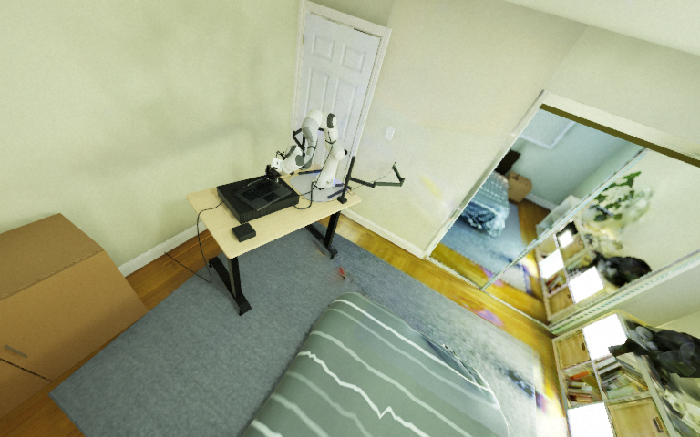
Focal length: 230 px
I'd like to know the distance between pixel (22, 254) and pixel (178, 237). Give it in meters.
1.09

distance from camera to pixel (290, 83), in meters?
2.61

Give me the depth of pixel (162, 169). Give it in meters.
1.86

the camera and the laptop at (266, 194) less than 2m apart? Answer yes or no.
yes

